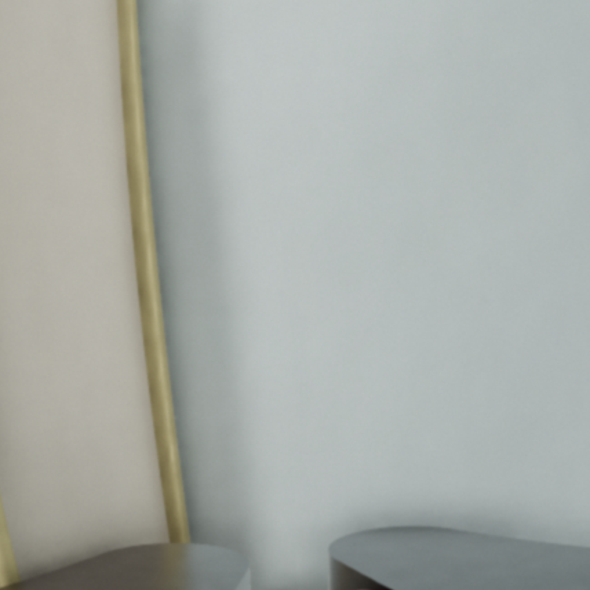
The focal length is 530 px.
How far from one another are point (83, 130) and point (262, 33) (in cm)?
3.3

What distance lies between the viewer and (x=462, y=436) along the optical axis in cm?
7.4

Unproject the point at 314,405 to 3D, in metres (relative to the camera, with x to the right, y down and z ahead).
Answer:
(0.003, 0.017, 0.081)

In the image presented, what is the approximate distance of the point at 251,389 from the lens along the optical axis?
0.276 ft

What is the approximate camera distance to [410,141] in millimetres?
75

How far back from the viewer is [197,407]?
87mm

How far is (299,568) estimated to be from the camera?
0.083 m

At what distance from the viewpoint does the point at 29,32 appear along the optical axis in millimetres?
63

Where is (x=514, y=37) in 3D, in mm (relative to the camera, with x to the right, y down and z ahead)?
(34, -38, 69)

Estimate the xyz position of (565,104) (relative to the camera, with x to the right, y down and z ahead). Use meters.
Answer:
(0.040, -0.027, 0.068)

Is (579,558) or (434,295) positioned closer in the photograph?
(579,558)

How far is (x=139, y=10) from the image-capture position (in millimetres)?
88

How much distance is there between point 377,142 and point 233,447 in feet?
0.175

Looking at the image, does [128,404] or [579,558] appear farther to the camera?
[128,404]

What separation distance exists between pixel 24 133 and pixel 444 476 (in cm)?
7.7

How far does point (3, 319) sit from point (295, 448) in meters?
0.048

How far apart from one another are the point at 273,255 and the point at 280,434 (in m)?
0.028

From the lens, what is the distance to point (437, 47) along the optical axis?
0.073 meters

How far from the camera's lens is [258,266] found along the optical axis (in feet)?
0.272

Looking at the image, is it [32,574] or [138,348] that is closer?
[32,574]

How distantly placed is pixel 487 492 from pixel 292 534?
0.106ft
